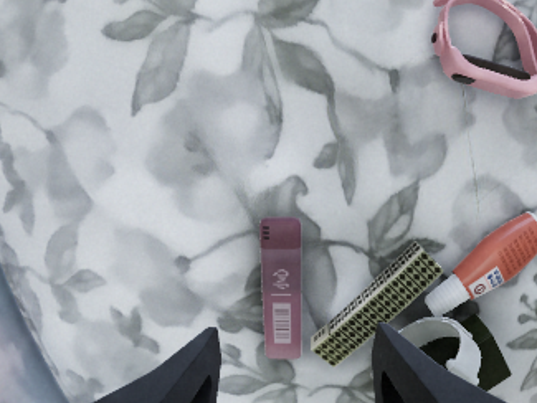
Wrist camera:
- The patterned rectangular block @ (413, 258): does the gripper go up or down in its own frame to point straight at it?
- In the gripper frame, the vertical direction toward the patterned rectangular block @ (413, 258) is down.
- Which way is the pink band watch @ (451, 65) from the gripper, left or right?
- Right, I think.
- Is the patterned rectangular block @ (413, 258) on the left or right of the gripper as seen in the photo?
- Right, I think.
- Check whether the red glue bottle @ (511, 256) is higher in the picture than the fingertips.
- Yes.
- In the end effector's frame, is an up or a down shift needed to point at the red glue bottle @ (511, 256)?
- For pointing at the red glue bottle @ (511, 256), the required vertical shift in the gripper's own frame is down.
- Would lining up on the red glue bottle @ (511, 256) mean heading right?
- yes
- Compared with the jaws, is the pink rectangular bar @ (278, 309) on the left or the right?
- Confirmed: left.
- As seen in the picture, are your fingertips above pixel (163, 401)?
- Yes.
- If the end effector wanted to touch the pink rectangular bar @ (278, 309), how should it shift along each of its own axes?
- Move 1.1 cm left, 4.3 cm down and 7.1 cm forward.
